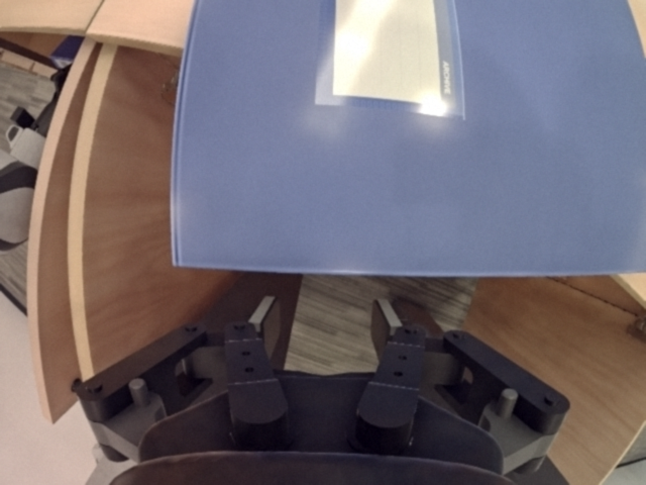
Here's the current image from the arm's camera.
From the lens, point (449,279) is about 1080 millimetres away.
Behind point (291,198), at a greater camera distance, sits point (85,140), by 48 millimetres.
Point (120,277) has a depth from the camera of 239 millimetres.
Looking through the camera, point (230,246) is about 120 millimetres away.
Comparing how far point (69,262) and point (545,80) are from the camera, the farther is point (69,262).
